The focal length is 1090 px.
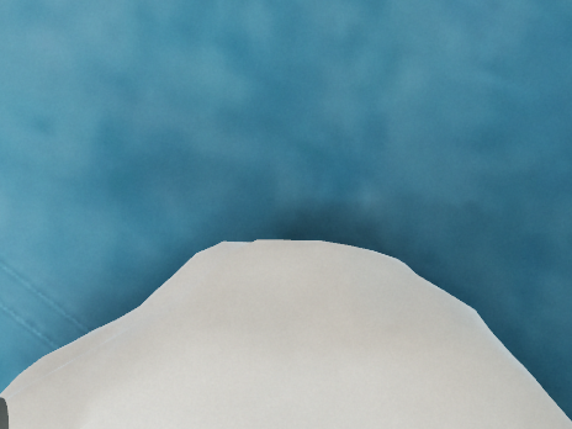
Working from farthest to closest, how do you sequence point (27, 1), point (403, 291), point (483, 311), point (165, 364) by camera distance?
1. point (483, 311)
2. point (27, 1)
3. point (403, 291)
4. point (165, 364)

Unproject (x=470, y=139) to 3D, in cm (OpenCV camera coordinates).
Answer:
(4.9, -2.0, 29.2)

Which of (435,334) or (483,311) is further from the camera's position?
(483,311)

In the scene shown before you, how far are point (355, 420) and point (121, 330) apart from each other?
6.2 centimetres

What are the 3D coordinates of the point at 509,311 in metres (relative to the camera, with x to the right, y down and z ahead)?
(0.062, 0.027, 0.305)

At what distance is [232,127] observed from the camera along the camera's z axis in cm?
29.2

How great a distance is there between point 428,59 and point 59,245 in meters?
0.112

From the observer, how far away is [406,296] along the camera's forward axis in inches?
9.56

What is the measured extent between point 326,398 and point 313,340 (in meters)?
0.012

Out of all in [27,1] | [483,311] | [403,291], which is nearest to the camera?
[403,291]

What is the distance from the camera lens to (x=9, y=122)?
0.292m

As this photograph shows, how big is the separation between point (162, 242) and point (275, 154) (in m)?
0.040

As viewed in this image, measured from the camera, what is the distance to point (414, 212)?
297 millimetres

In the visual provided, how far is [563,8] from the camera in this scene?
28.2 centimetres

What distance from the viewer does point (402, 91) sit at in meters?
0.289

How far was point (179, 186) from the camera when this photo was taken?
296 mm

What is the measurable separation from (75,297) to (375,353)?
4.40 inches

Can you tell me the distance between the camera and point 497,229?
0.298 metres

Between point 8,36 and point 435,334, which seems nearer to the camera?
point 435,334

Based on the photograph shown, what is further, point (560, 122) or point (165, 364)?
point (560, 122)

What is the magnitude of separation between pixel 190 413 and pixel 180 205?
0.095 m

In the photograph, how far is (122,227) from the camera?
30.0cm

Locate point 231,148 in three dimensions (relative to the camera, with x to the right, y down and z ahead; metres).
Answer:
(-0.015, -0.018, 0.293)
